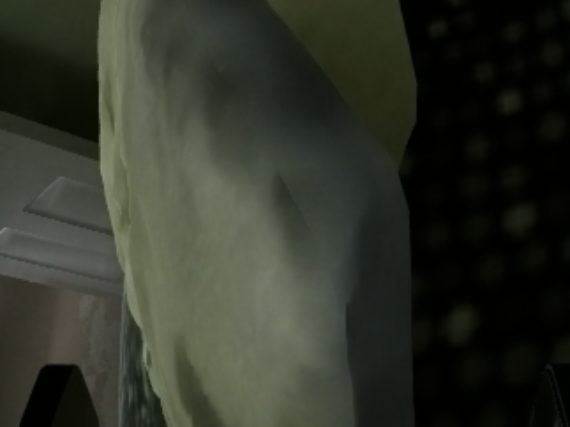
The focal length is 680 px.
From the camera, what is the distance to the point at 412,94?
23.0 cm

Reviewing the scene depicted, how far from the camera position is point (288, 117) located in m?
0.11

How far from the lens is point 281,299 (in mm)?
94

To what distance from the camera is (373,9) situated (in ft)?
0.82

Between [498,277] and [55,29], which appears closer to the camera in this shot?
[498,277]

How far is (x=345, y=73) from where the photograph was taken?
24.7cm

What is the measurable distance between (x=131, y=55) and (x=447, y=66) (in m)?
0.13

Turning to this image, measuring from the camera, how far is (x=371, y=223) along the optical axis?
0.309 feet

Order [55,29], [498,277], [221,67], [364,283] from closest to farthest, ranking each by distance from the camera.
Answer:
[364,283]
[221,67]
[498,277]
[55,29]

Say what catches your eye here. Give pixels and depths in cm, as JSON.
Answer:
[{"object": "white crumpled cloth", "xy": [313, 406], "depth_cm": 9.5}]

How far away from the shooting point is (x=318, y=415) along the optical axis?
0.10 meters

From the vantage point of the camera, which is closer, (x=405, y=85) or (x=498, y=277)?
(x=498, y=277)

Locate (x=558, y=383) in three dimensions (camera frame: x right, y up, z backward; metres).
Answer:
(0.046, -0.029, -0.106)

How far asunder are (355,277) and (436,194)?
15.3cm

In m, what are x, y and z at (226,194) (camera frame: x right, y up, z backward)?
(-0.010, 0.003, -0.112)

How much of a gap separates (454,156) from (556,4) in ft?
0.22

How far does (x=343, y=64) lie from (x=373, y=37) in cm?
1.5

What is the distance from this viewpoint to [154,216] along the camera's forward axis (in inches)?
5.64
